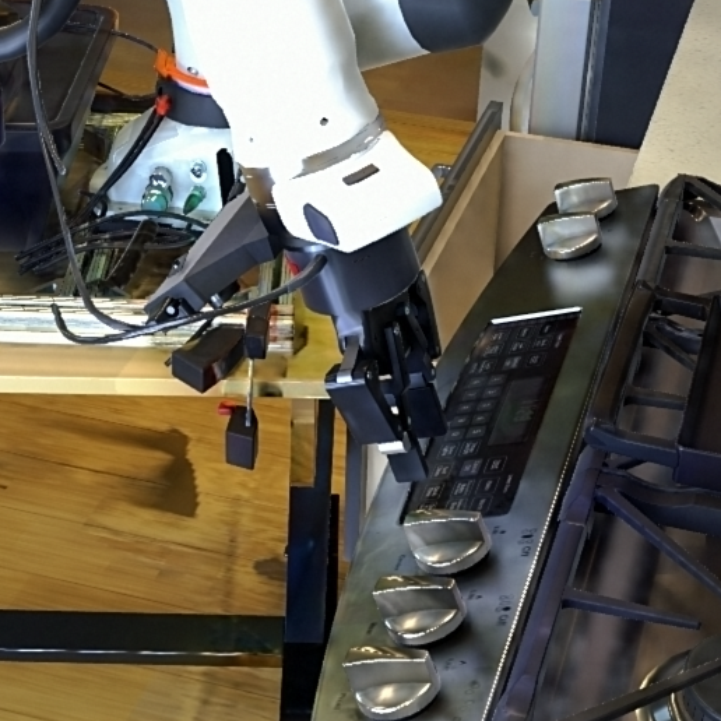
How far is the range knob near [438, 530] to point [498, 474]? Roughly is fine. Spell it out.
Eleven centimetres.

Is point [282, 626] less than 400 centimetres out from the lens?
Yes.

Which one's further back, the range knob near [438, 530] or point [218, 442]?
Point [218, 442].

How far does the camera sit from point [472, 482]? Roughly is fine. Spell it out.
One hundred fifteen centimetres.

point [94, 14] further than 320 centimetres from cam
No.

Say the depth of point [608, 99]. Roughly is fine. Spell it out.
Two hundred twenty centimetres.

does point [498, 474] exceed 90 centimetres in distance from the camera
Yes.

